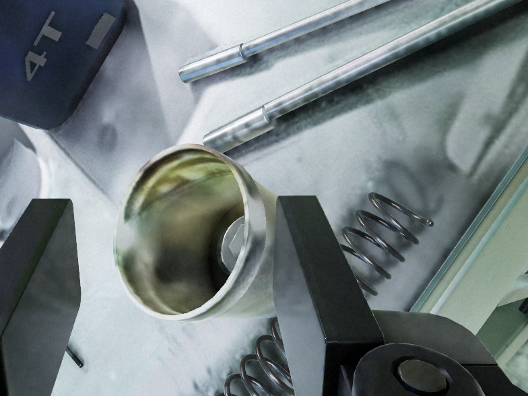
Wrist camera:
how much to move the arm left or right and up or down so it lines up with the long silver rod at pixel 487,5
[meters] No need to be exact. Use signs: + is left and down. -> [-0.16, -0.02]
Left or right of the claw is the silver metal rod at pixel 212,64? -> right
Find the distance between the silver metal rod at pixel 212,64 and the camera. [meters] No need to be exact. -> 0.41
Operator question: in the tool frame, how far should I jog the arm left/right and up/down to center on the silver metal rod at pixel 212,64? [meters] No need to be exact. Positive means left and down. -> [-0.02, 0.03]
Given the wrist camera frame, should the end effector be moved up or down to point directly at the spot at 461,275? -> down
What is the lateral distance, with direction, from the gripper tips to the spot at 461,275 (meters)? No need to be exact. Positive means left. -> -0.14
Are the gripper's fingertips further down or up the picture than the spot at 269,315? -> up
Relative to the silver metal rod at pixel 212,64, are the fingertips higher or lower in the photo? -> lower
